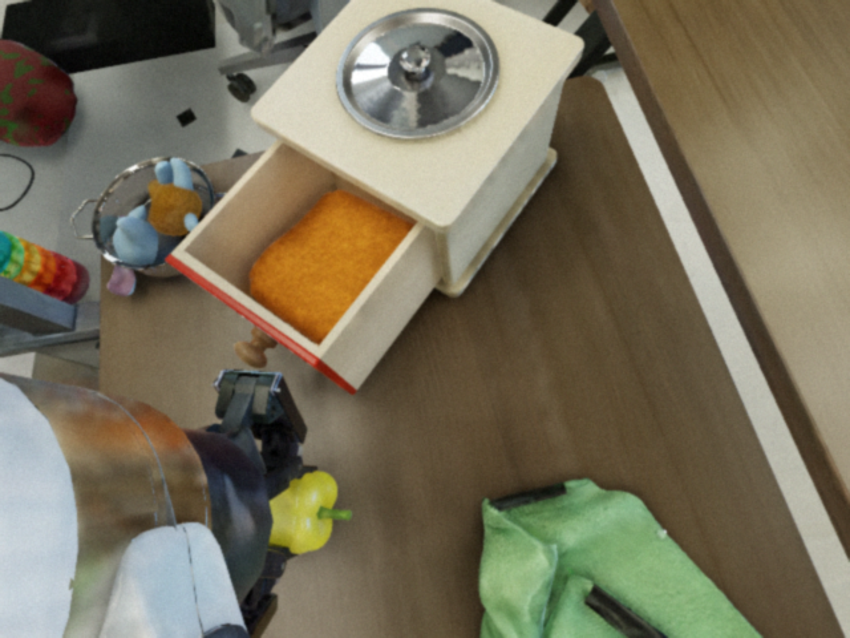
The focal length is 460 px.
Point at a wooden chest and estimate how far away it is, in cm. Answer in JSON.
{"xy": [421, 186], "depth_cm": 25.4}
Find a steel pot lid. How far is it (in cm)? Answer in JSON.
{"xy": [393, 64], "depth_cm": 27.7}
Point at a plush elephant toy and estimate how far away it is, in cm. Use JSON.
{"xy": [134, 246], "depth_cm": 35.0}
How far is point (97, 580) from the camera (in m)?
0.084
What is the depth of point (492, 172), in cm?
25.4
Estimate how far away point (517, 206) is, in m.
0.361
